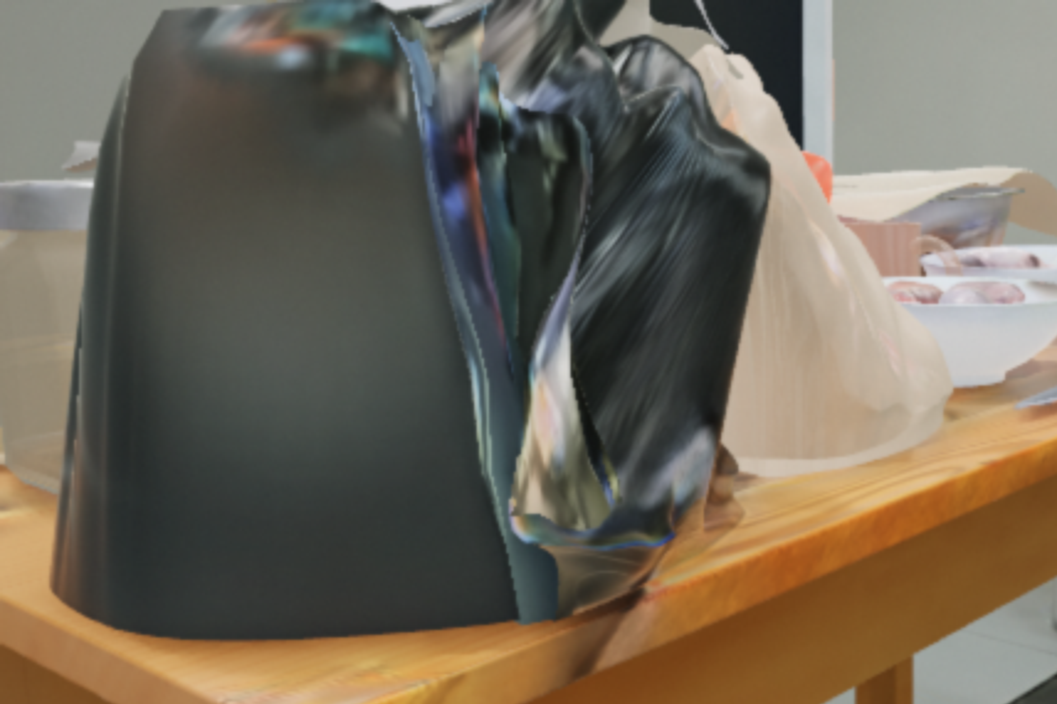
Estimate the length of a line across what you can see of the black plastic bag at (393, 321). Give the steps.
Physical span ~ 24.1 cm
Opposite edges: (77, 321), (743, 321)
Apparent span = 743 - 77 = 666 px
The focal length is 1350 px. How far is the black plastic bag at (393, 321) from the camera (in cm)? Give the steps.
Depth = focal length * physical span / apparent span = 1350 * 24.1 / 666 = 48.9 cm
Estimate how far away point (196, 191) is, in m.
0.439
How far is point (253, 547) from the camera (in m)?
0.440
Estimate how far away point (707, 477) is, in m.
0.519
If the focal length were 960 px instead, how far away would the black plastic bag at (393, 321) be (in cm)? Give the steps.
Depth = focal length * physical span / apparent span = 960 * 24.1 / 666 = 34.7 cm
